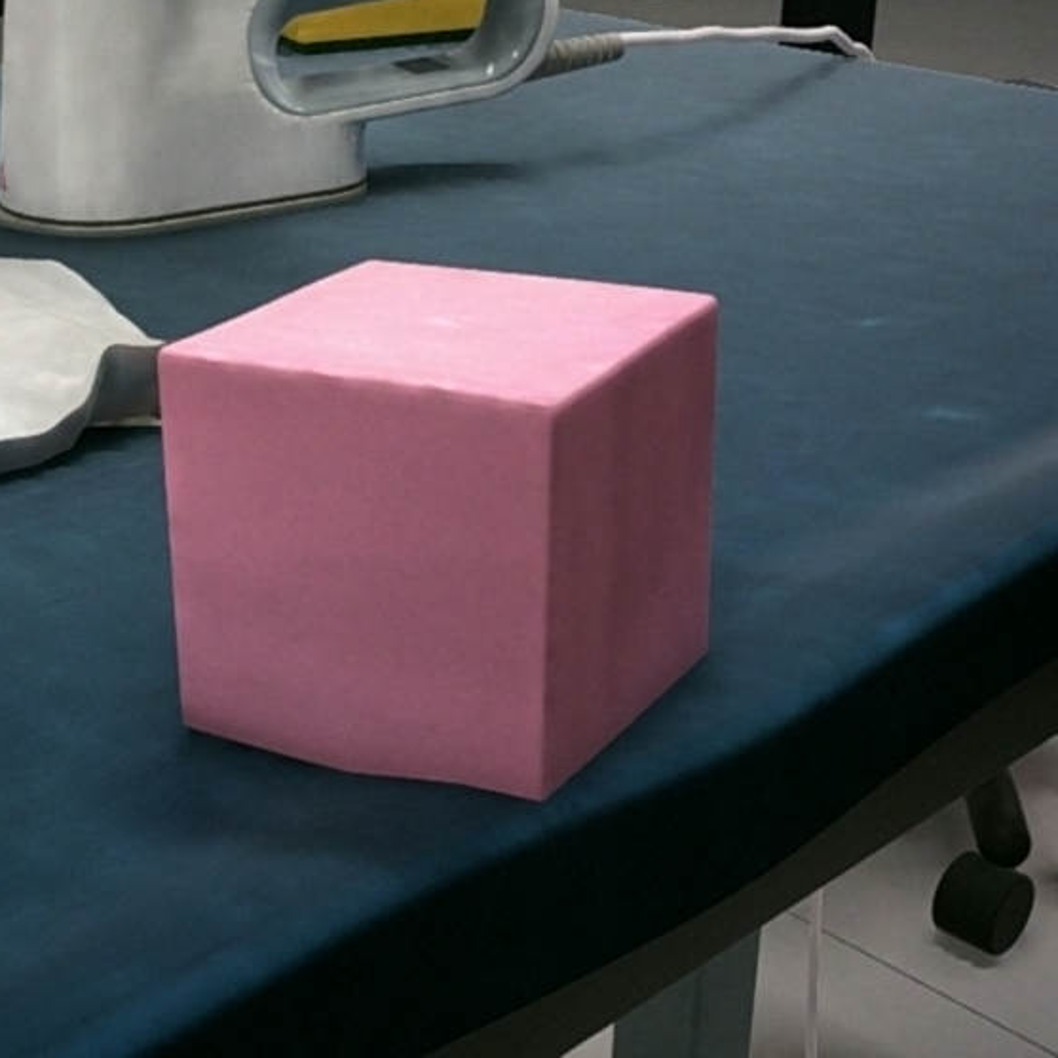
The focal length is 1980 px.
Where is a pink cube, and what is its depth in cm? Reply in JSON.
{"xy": [547, 447], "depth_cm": 28.8}
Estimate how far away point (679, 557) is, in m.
0.342
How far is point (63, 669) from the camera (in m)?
0.366
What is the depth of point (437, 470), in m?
0.299
